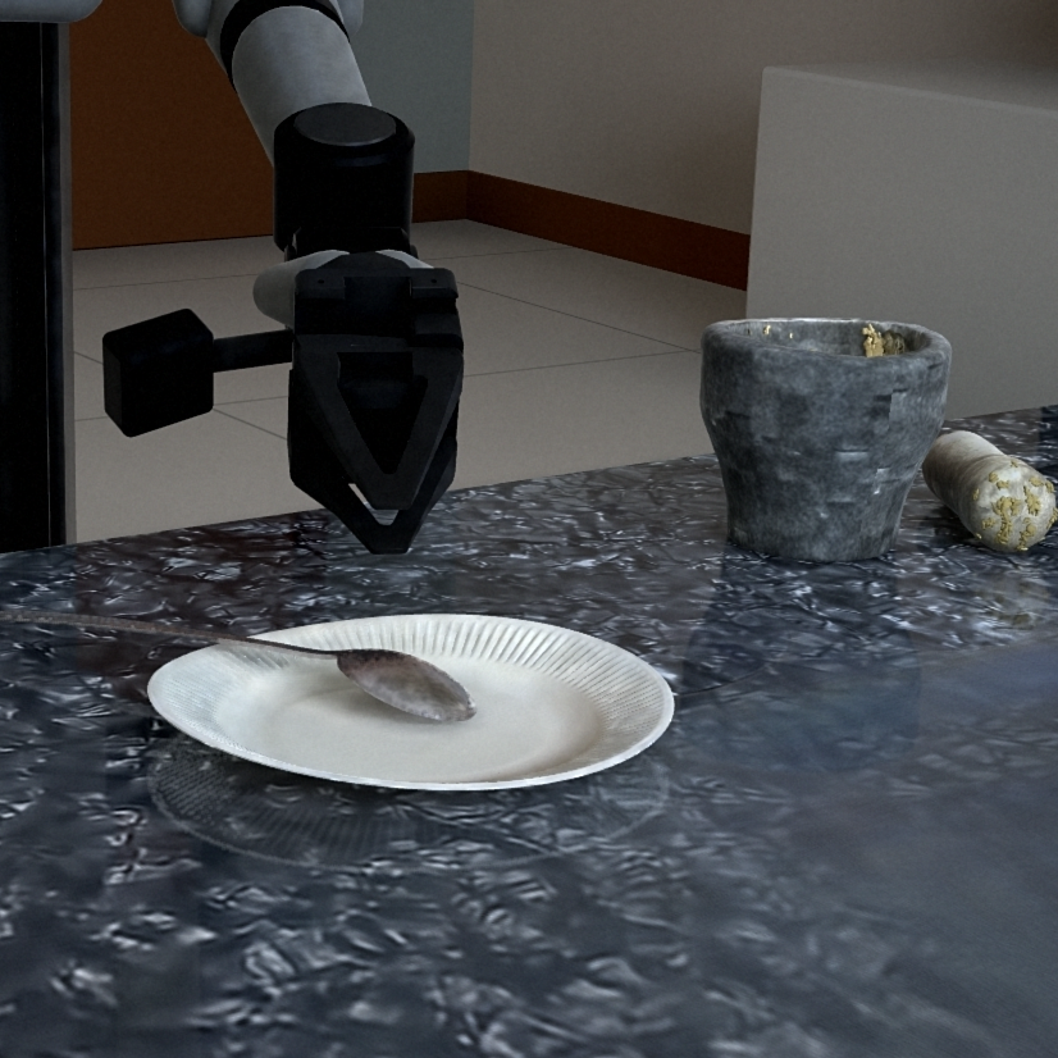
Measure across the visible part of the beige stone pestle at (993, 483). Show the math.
Real span ≈ 3.7 cm
Endpoints: (965, 526), (1011, 457)
Apparent span = √((1011 - 965)² + (526 - 457)²) = 83 px
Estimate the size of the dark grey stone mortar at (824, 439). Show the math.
Real span ≈ 9.8 cm
Endpoints: (709, 439), (936, 439)
Apparent span = 936 - 709 = 227 px
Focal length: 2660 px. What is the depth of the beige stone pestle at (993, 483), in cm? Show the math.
Distance from the camera = focal length · real span / apparent span = 2660 · 3.7 / 83 = 118.6 cm
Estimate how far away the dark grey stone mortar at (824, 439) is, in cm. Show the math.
Distance from the camera = focal length · real span / apparent span = 2660 · 9.8 / 227 = 114.8 cm
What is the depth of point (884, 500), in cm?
115.5
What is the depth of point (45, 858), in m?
0.820
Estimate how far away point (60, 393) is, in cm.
159.2
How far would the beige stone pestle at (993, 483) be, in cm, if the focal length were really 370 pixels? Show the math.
Distance from the camera = focal length · real span / apparent span = 370 · 3.7 / 83 = 16.5 cm
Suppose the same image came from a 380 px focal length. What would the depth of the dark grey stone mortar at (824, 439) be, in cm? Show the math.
Distance from the camera = focal length · real span / apparent span = 380 · 9.8 / 227 = 16.4 cm
